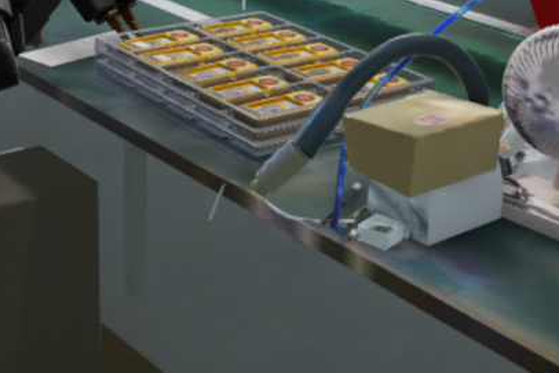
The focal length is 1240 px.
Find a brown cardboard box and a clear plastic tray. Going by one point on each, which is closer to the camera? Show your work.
Brown cardboard box: at (409, 152), depth ≈ 147.2 cm
Clear plastic tray: at (109, 47), depth ≈ 211.1 cm
Depths: 147.2 < 211.1
Closer: brown cardboard box
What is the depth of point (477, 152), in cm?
154.5
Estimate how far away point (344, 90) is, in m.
1.44
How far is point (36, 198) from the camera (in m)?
2.15
